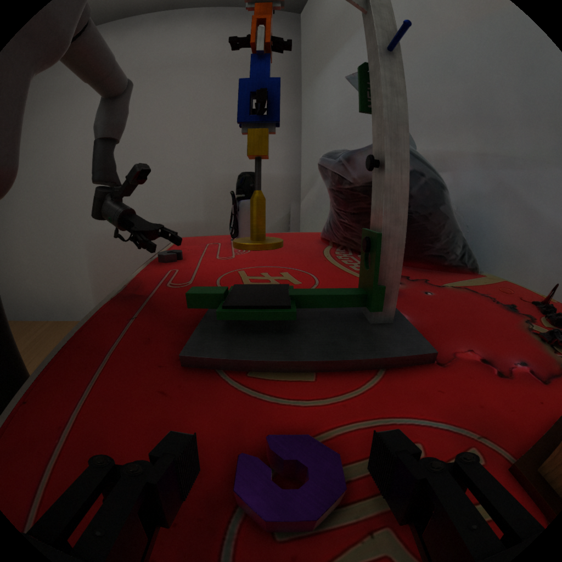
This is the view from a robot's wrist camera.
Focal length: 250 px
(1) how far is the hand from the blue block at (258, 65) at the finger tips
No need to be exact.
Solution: 9 inches
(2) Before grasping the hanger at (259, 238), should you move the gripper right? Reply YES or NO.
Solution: NO
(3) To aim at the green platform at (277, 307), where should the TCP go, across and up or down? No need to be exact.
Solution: 0 inches left, then 2 inches up
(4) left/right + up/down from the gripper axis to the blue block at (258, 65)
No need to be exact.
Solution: 1 inch left, then 9 inches up
